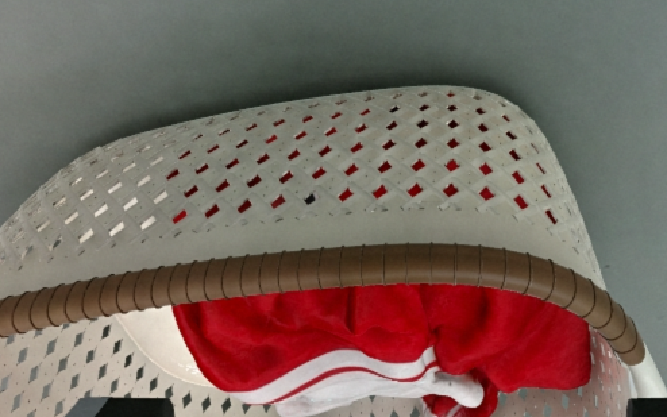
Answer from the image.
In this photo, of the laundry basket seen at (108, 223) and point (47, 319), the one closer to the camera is point (47, 319).
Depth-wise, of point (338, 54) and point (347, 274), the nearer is point (347, 274).
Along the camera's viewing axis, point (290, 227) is 12 in out.
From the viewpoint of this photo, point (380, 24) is 15 in away.
